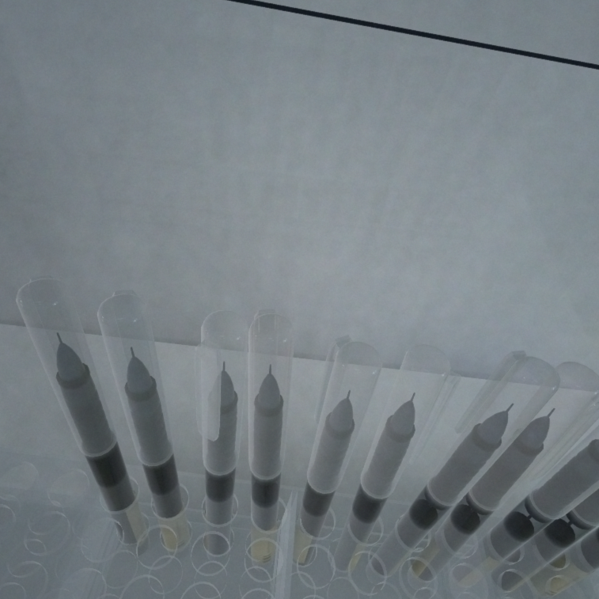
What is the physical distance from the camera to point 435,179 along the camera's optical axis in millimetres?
179

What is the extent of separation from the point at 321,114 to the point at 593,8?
0.300 feet

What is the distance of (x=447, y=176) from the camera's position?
7.01 inches

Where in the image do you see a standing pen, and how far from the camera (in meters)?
[43,314], 0.087 meters

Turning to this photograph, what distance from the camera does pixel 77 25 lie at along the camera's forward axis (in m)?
0.143

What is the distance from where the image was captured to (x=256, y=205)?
0.190 m

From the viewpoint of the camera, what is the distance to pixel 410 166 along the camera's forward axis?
175 mm

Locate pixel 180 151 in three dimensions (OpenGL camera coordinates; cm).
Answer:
(-4.9, 6.1, -17.3)

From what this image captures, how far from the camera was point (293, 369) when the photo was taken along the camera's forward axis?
0.260 metres

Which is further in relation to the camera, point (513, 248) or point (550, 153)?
point (513, 248)

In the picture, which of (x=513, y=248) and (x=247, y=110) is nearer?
(x=247, y=110)

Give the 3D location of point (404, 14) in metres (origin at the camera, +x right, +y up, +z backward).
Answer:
(0.034, 0.092, -0.138)

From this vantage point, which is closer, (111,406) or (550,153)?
(550,153)

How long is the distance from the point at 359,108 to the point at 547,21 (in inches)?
2.53

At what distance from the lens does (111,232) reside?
0.203 m

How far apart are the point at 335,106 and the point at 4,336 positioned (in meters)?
0.229

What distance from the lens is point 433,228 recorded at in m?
0.197

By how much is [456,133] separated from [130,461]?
21.0cm
